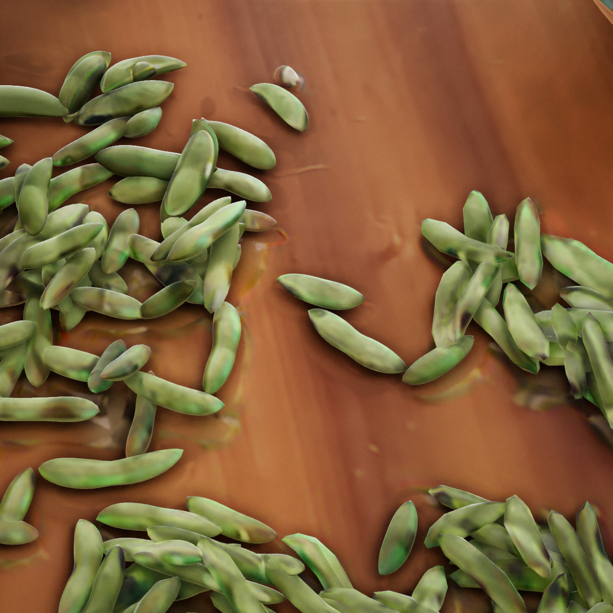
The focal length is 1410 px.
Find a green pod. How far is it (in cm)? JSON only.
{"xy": [67, 471], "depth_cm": 48.7}
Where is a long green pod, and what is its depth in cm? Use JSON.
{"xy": [241, 184], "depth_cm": 54.6}
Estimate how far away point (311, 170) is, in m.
0.56
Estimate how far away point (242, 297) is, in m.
0.53
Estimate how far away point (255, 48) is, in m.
0.59
